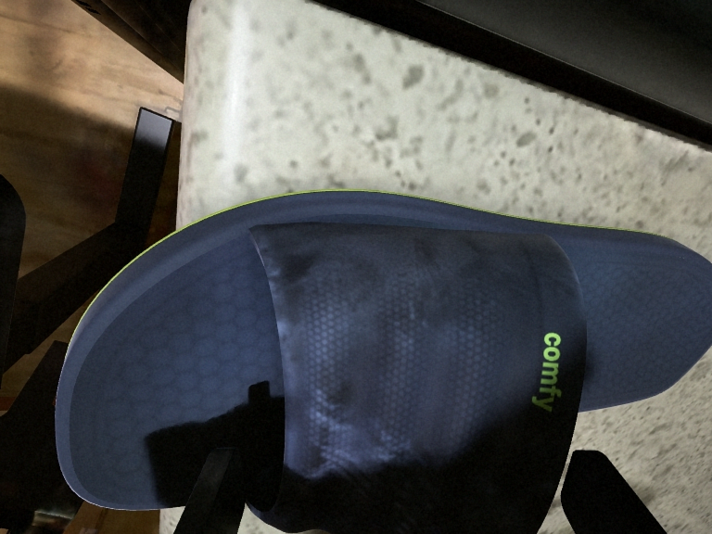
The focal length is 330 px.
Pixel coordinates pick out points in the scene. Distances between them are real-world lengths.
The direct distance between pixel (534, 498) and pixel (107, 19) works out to twelve inches.
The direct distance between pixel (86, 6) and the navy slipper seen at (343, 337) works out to nine inches.
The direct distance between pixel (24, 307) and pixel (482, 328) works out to twenty-two inches.
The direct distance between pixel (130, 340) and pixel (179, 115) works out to thirty-six inches.
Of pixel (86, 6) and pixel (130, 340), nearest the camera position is pixel (130, 340).
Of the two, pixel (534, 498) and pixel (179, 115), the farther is pixel (179, 115).
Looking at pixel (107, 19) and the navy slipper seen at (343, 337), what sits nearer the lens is the navy slipper seen at (343, 337).
